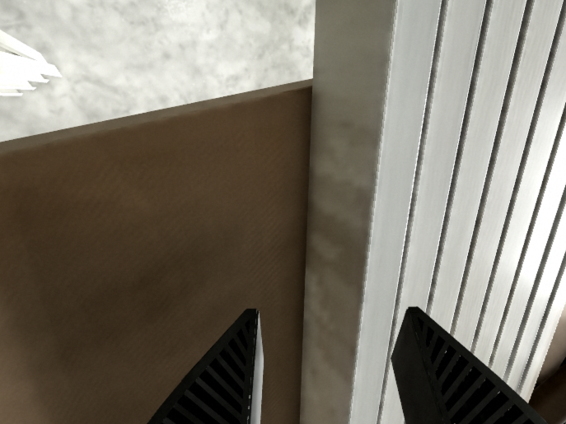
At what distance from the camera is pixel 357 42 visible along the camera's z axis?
13.1cm

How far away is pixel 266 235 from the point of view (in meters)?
0.18

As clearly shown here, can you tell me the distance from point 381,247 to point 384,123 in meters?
0.05

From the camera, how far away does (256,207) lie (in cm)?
16.9

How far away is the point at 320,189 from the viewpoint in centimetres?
16.8

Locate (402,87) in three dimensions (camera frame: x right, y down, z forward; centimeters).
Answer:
(4.0, -4.1, 12.6)

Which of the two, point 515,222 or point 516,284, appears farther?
point 516,284

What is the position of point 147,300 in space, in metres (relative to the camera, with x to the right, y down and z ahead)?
(-0.057, 0.037, 0.160)

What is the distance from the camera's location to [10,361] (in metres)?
0.14

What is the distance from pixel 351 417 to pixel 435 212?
107 mm

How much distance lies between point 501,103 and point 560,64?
0.121ft

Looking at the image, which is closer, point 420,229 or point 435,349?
point 435,349

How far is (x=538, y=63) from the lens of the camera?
15.4 cm

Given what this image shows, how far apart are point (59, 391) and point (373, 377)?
137 mm

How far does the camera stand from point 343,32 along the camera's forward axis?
0.447 ft

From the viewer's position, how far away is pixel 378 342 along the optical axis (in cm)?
17.0

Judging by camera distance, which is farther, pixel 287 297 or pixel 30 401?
pixel 287 297
